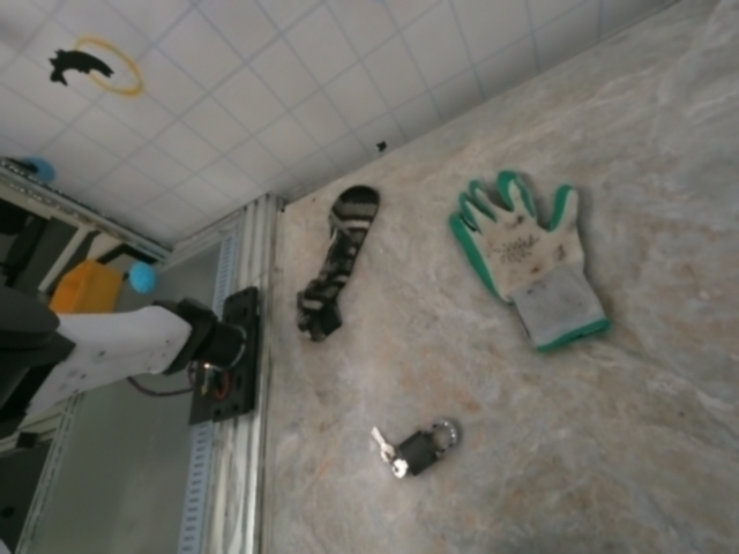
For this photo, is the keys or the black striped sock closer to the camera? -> keys
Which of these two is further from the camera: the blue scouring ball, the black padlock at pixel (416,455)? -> blue scouring ball
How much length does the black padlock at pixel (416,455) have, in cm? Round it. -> 6
